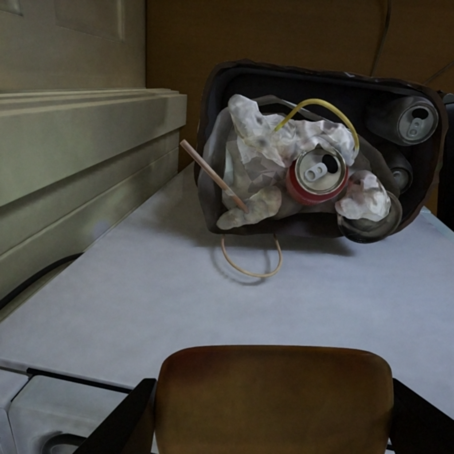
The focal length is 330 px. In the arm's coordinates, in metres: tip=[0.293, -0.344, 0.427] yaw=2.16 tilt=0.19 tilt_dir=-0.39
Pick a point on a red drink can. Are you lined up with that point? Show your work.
Red drink can: pixel (309, 171)
Where the gripper would land: (278, 158)
Offset right in the picture ≈ 0.034 m
Offset up in the picture ≈ 0.005 m (measured in the arm's xy plane; from this camera angle, the point appears below the landing spot)
Picture right, in the arm's axes = (cos(yaw), sin(yaw)) = (cos(2.16), sin(2.16)) = (-0.556, 0.831)
Picture up, in the arm's axes = (-sin(yaw), cos(yaw)) = (-0.831, -0.556)
Move = offset right * picture right + offset up * picture up = 0.034 * (-0.556, 0.831) + 0.005 * (-0.831, -0.556) = (-0.023, 0.025) m
Goal = tip + move = (0.293, -0.344) + (-0.023, 0.025) = (0.270, -0.319) m
Distance to move = sqrt((-0.023)^2 + 0.025^2) = 0.034 m
Lined up (within 0.02 m)? 0.034 >= 0.02, so no
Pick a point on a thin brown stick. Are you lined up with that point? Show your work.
Thin brown stick: pixel (236, 199)
Where the gripper would land: (278, 158)
Offset right in the picture ≈ -0.045 m
Offset up in the picture ≈ -0.035 m
Picture right, in the arm's axes = (cos(yaw), sin(yaw)) = (cos(2.16), sin(2.16)) = (-0.556, 0.831)
Picture up, in the arm's axes = (-sin(yaw), cos(yaw)) = (-0.831, -0.556)
Move = offset right * picture right + offset up * picture up = -0.045 * (-0.556, 0.831) + (-0.035) * (-0.831, -0.556) = (0.054, -0.018) m
Goal = tip + move = (0.293, -0.344) + (0.054, -0.018) = (0.347, -0.362) m
Distance to move = sqrt(0.054^2 + (-0.018)^2) = 0.057 m
Lined up (within 0.02 m)? 0.057 >= 0.02, so no
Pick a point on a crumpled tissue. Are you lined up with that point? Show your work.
Crumpled tissue: pixel (269, 201)
Where the gripper would land: (278, 158)
Offset right in the picture ≈ -0.007 m
Offset up in the picture ≈ -0.037 m
Picture right, in the arm's axes = (cos(yaw), sin(yaw)) = (cos(2.16), sin(2.16)) = (-0.556, 0.831)
Picture up, in the arm's axes = (-sin(yaw), cos(yaw)) = (-0.831, -0.556)
Move = offset right * picture right + offset up * picture up = -0.007 * (-0.556, 0.831) + (-0.037) * (-0.831, -0.556) = (0.035, 0.015) m
Goal = tip + move = (0.293, -0.344) + (0.035, 0.015) = (0.328, -0.329) m
Distance to move = sqrt(0.035^2 + 0.015^2) = 0.038 m
Lined up (within 0.02 m)? 0.038 >= 0.02, so no
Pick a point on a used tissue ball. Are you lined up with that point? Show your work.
Used tissue ball: pixel (363, 194)
Where the gripper would land: (278, 158)
Offset right in the picture ≈ 0.101 m
Offset up in the picture ≈ -0.027 m
Picture right, in the arm's axes = (cos(yaw), sin(yaw)) = (cos(2.16), sin(2.16)) = (-0.556, 0.831)
Picture up, in the arm's axes = (-sin(yaw), cos(yaw)) = (-0.831, -0.556)
Move = offset right * picture right + offset up * picture up = 0.101 * (-0.556, 0.831) + (-0.027) * (-0.831, -0.556) = (-0.034, 0.099) m
Goal = tip + move = (0.293, -0.344) + (-0.034, 0.099) = (0.259, -0.245) m
Distance to move = sqrt((-0.034)^2 + 0.099^2) = 0.105 m
Lined up (within 0.02 m)? 0.105 >= 0.02, so no
